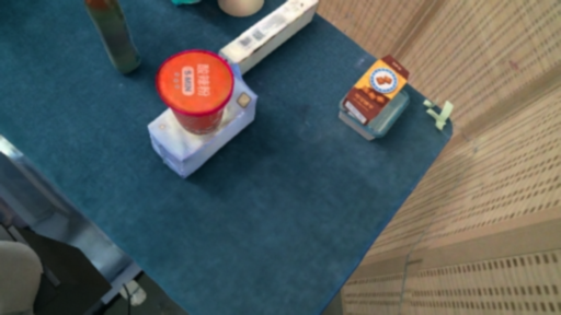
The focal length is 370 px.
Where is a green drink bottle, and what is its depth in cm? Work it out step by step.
Pixel: (105, 13)
Opposite edges: (100, 39), (128, 25)
Size in the image = sqrt((128 - 100)^2 + (39 - 25)^2) = 31 px
Actual size ≈ 5.7 cm
Distance from the camera = focal length * actual size / size in the image = 370 * 5.7 / 31 = 68.0 cm
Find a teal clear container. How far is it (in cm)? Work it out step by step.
Pixel: (368, 136)
Opposite edges: (339, 114), (371, 138)
Size in the image = sqrt((371 - 339)^2 + (138 - 114)^2) = 40 px
Actual size ≈ 8.7 cm
Distance from the camera = focal length * actual size / size in the image = 370 * 8.7 / 40 = 80.5 cm
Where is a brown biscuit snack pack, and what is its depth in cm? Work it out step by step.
Pixel: (367, 106)
Opposite edges: (362, 76), (389, 101)
Size in the image = sqrt((389 - 362)^2 + (101 - 76)^2) = 37 px
Actual size ≈ 7.7 cm
Distance from the camera = focal length * actual size / size in the image = 370 * 7.7 / 37 = 77.0 cm
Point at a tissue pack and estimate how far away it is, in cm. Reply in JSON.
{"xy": [189, 150], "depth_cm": 66.7}
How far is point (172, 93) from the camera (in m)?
0.576
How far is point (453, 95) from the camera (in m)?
1.237
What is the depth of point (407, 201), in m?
1.273
